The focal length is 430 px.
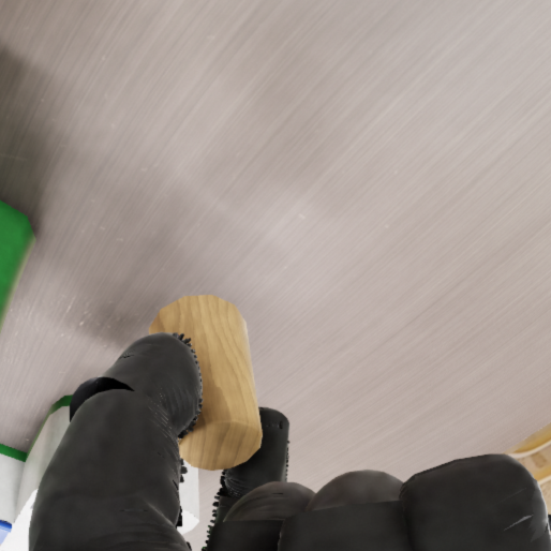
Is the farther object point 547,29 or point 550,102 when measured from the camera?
point 550,102

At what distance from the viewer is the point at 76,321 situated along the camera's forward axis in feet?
0.676

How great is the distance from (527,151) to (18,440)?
1.269 feet

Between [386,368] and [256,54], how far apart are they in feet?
0.654

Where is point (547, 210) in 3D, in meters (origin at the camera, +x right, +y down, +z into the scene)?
(0.143, -0.037, 0.192)

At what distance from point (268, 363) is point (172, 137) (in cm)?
14.2

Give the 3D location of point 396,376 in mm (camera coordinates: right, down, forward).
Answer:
(80, 66, 267)

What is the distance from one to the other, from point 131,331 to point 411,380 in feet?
0.600

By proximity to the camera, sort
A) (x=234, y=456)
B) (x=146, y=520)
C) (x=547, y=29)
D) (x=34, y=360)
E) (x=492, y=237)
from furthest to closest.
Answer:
(x=34, y=360)
(x=492, y=237)
(x=547, y=29)
(x=234, y=456)
(x=146, y=520)

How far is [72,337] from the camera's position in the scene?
0.213 m

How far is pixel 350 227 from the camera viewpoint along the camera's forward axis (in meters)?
0.190

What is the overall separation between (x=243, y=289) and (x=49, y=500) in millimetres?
163

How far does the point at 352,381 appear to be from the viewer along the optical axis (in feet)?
0.867

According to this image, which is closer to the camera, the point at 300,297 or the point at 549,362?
the point at 300,297

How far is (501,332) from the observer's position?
25.2cm

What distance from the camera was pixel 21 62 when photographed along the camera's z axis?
4.90 inches

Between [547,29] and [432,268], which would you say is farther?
[432,268]

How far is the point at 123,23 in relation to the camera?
124mm

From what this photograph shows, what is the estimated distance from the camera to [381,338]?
0.789 feet

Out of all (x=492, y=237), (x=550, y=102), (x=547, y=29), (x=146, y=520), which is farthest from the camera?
(x=492, y=237)

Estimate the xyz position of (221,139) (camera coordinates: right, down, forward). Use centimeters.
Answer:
(-2.1, -5.2, 15.7)

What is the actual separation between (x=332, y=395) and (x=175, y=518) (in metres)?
0.224

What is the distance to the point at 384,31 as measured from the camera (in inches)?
5.33
